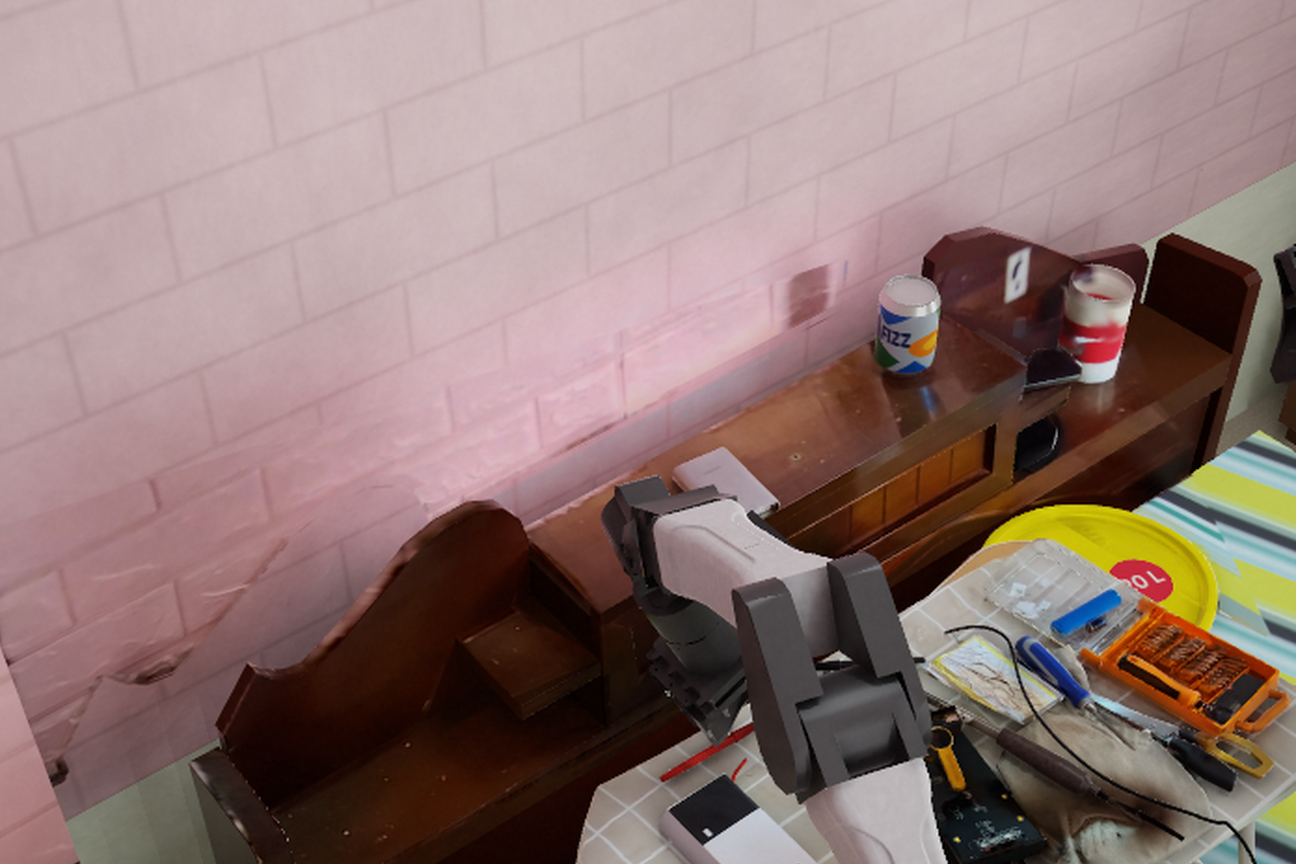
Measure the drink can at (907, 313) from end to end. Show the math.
True size ≈ 10.4 cm
Endpoints: (901, 374), (912, 275)
Size in the image = √((912 − 901)² + (374 − 275)²) = 100 px
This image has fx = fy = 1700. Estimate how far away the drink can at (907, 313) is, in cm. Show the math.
Depth = focal length × true size / size in the image = 1700 × 10.4 / 100 = 176.8 cm
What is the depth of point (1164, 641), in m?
1.513
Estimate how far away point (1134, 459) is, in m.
2.122
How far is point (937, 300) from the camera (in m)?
1.765
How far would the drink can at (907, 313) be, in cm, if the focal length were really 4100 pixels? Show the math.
Depth = focal length × true size / size in the image = 4100 × 10.4 / 100 = 426.4 cm
